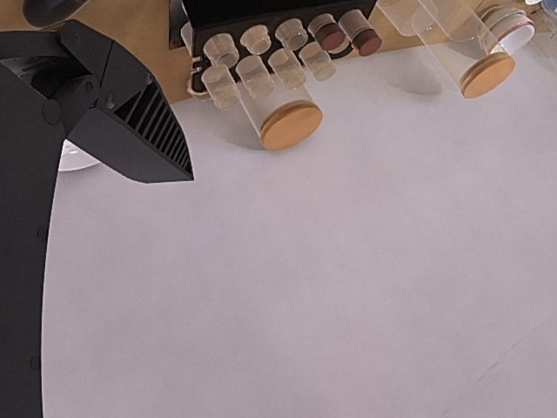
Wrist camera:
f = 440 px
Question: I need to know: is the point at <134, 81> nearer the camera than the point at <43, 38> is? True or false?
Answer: False

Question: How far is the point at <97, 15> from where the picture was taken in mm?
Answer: About 397 mm.

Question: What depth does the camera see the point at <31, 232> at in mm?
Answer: 75 mm, roughly.

